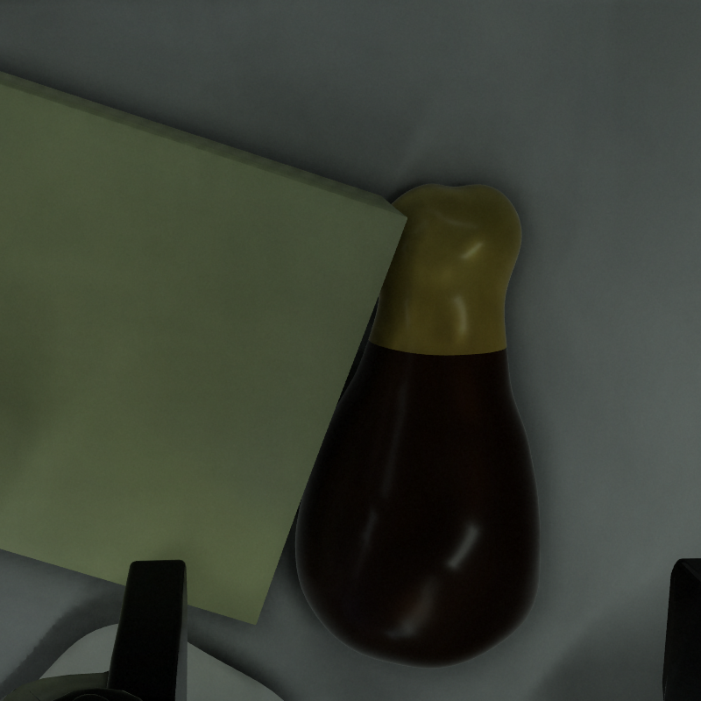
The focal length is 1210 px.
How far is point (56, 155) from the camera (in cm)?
19.6
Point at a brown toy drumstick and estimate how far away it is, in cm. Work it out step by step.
Position in the image: (416, 562)
Edges: (417, 186), (417, 667)
Apparent span = 667 − 186 = 481 px
Actual span ≈ 8.3 cm
Depth = focal length × actual span / apparent span = 1210 × 8.3 / 481 = 20.9 cm
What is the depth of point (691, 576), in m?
0.150
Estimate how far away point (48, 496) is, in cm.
21.1
